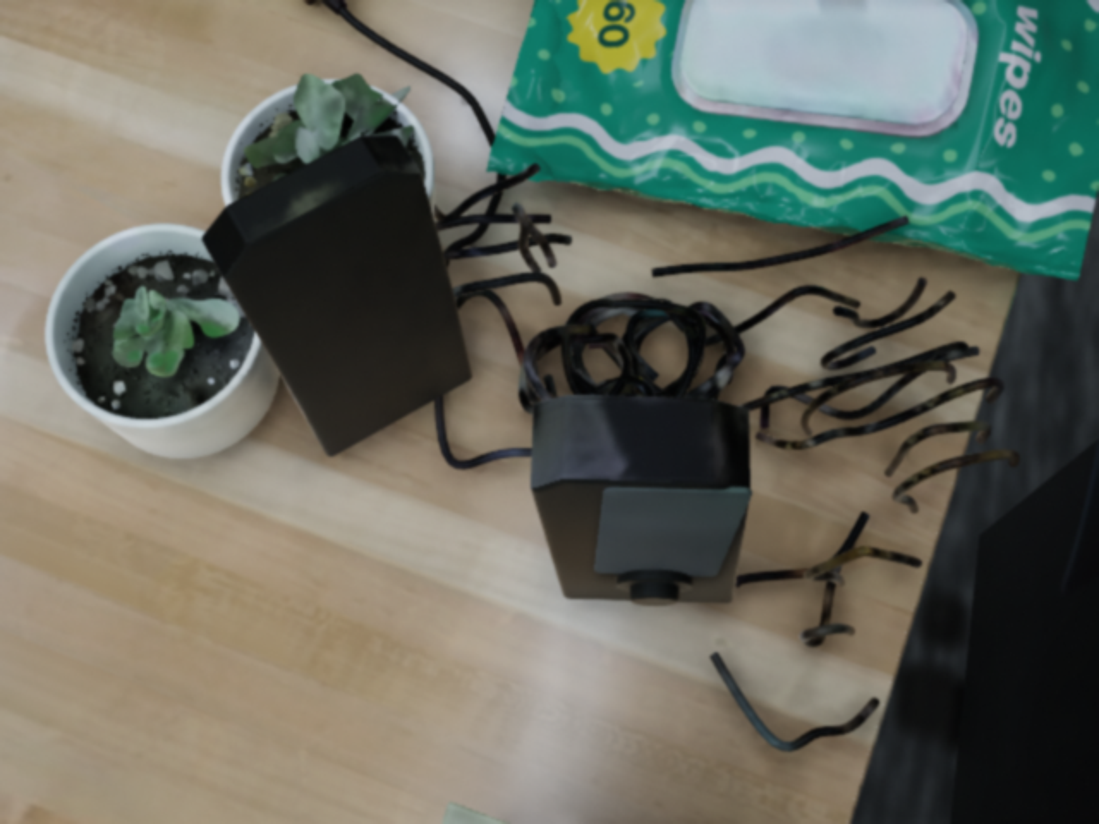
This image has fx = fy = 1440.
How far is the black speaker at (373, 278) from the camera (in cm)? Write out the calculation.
Actual size ≈ 6.6 cm
Edge pixels: (261, 341), (439, 242)
Apparent size = sqrt((439 - 261)^2 + (341 - 242)^2) = 204 px
Distance = focal length * actual size / apparent size = 1440 * 6.6 / 204 = 46.6 cm
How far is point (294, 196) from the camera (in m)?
0.42
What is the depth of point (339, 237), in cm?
43.9
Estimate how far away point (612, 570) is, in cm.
51.0
